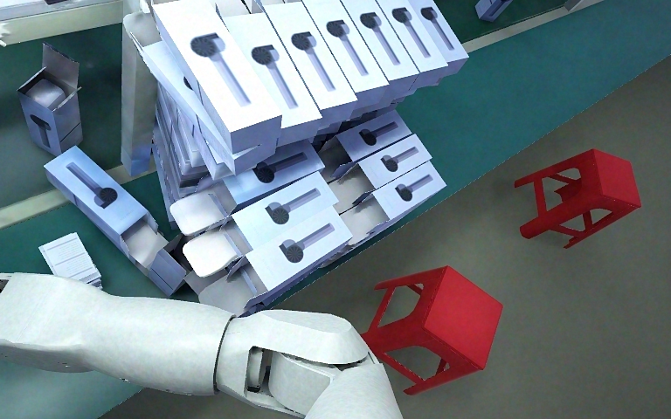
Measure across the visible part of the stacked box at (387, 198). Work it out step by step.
Physical span ≈ 6.9 cm
Opposite edges: (380, 187), (398, 216)
Span in the image = √((398 - 380)² + (216 - 187)²) = 34 px
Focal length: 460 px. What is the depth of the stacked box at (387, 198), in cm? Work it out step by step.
Depth = focal length × physical span / span in the image = 460 × 6.9 / 34 = 93.4 cm
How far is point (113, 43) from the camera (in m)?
1.12
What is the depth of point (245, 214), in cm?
74.4
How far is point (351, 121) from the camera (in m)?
1.04
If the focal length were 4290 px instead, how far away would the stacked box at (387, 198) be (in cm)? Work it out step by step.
Depth = focal length × physical span / span in the image = 4290 × 6.9 / 34 = 870.6 cm
